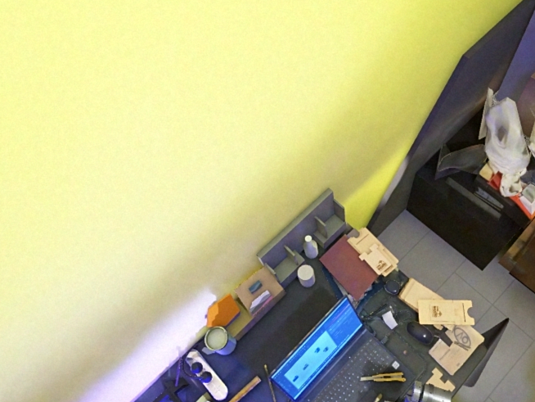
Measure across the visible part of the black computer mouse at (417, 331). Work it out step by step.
Actual size ~ 10.0 cm
Edge pixels: (407, 324), (431, 340)
Apparent size = sqrt((431 - 407)**2 + (340 - 324)**2) = 29 px
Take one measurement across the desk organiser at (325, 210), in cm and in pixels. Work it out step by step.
Actual size ~ 37.0 cm
Edge pixels: (269, 271), (341, 205)
Apparent size = sqrt((341 - 269)**2 + (271 - 205)**2) = 98 px
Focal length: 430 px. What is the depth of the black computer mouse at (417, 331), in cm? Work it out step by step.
Depth = focal length * actual size / apparent size = 430 * 10.0 / 29 = 148.3 cm
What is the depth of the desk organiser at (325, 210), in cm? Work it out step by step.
Depth = focal length * actual size / apparent size = 430 * 37.0 / 98 = 162.3 cm
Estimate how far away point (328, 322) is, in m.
1.45
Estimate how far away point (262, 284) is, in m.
1.59
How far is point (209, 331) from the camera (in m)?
1.54
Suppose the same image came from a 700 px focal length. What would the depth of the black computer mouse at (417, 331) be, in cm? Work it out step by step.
Depth = focal length * actual size / apparent size = 700 * 10.0 / 29 = 241.4 cm
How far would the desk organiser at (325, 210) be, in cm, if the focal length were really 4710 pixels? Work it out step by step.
Depth = focal length * actual size / apparent size = 4710 * 37.0 / 98 = 1778.3 cm
